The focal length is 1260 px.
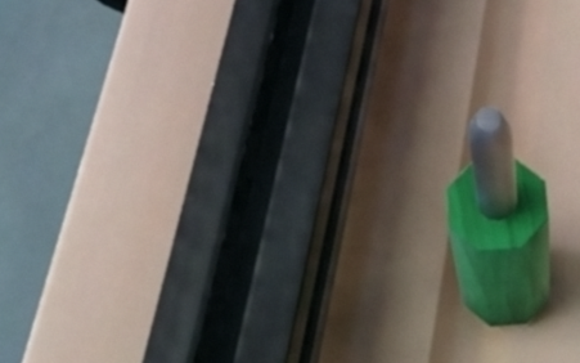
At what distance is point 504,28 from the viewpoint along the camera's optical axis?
20.7 cm

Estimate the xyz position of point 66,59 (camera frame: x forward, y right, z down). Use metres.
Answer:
(1.191, -0.205, -0.112)

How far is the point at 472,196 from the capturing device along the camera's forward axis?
0.531 ft

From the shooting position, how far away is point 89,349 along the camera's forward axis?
197 mm

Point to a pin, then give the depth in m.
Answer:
(506, 263), 0.162 m

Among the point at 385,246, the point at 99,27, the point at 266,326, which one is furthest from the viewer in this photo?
the point at 99,27

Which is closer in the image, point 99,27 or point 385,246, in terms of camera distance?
point 385,246

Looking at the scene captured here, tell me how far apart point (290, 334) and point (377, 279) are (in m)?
0.027

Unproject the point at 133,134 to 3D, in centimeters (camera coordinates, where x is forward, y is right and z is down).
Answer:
(21.2, -2.6, -0.8)

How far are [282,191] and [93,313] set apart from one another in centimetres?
4.0

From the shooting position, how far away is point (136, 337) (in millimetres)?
196

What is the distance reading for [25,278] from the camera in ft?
3.619

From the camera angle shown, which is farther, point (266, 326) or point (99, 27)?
point (99, 27)

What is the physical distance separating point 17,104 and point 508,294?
104.8 centimetres

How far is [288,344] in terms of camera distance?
17.0cm

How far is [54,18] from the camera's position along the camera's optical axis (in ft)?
3.982

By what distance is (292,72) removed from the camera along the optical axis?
19.5cm

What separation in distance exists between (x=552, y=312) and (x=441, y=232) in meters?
0.021
